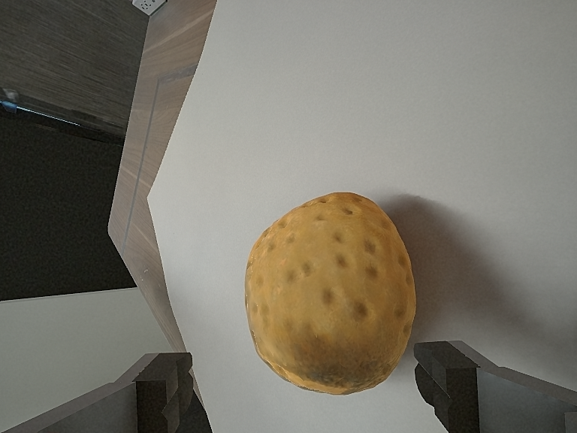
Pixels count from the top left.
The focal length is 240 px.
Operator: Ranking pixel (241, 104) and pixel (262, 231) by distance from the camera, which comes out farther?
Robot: pixel (241, 104)
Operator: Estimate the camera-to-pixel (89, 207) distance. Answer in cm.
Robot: around 156.0 centimeters
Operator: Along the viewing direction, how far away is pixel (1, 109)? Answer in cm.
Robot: around 124.1 centimeters
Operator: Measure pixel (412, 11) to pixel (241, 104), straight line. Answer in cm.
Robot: around 19.9 centimeters
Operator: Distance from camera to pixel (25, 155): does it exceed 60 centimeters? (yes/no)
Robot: yes
